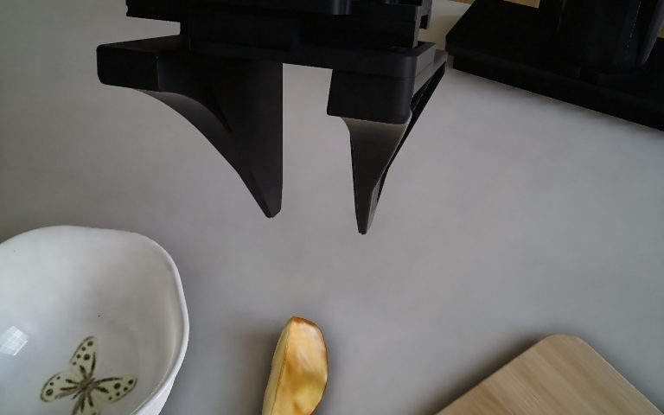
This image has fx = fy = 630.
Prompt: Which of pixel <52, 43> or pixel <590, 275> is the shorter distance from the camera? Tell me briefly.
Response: Should be pixel <590, 275>.

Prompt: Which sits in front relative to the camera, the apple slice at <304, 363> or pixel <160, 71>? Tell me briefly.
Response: The closer one is pixel <160, 71>.

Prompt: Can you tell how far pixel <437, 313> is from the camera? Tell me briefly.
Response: Roughly 32.1 centimeters.

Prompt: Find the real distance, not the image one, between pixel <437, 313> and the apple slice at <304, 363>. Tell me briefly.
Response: Somewhere around 7.5 centimeters.

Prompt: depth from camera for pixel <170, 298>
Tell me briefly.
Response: Looks like 27.5 centimeters.

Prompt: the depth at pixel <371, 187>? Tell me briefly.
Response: Pixel <371, 187> sits about 23.0 centimeters away.

